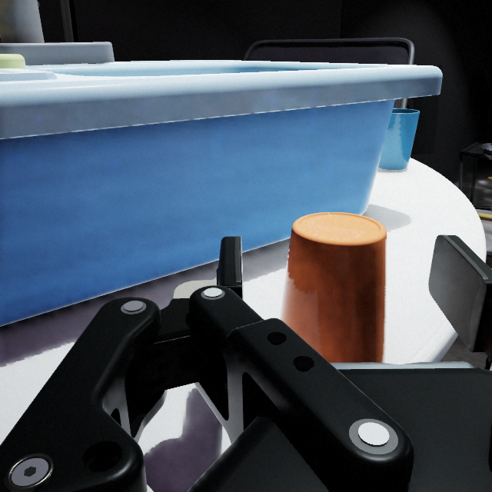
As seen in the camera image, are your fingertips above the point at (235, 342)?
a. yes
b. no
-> a
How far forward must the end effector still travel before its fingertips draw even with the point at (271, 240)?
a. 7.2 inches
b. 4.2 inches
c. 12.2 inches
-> b
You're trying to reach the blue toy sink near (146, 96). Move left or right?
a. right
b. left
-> b
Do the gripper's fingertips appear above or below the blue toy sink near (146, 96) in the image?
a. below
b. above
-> a
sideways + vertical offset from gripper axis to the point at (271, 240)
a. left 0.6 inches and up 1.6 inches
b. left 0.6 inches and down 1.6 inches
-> b
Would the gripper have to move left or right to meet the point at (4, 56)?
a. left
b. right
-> a
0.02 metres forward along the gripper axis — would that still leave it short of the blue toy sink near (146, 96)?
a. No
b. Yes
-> b
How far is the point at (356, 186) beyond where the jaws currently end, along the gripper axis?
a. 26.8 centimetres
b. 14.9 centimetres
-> b
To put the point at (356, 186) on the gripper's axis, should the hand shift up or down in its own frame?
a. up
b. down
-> b
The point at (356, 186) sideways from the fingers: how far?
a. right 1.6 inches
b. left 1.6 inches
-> a
